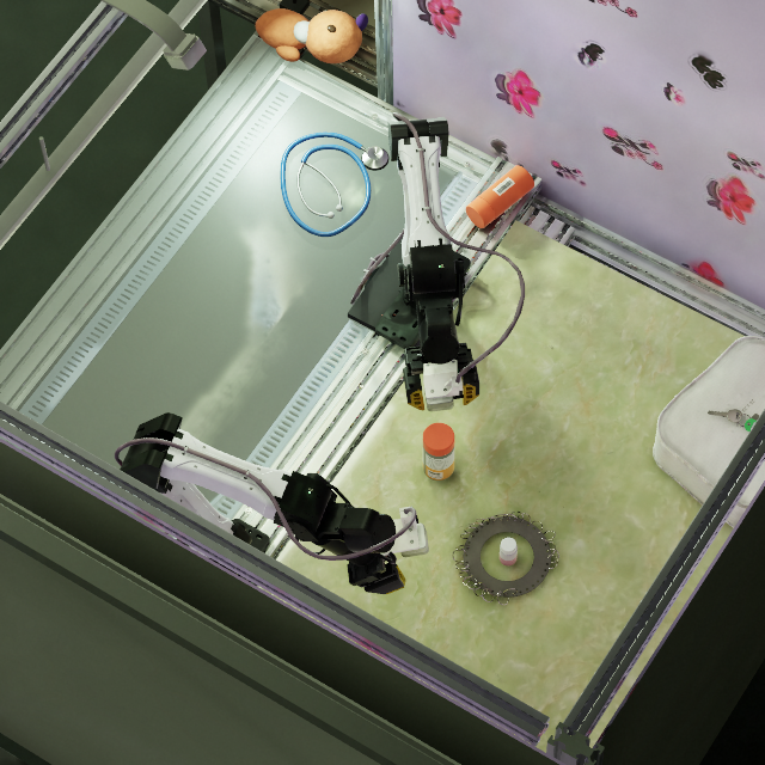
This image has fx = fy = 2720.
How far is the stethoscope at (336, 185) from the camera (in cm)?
485.1
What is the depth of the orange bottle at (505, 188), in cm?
459.6
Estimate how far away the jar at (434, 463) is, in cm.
444.3
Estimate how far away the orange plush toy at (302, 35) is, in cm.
485.9
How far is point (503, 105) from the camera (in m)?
4.570
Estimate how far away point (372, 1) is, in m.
4.868
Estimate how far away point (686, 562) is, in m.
3.224
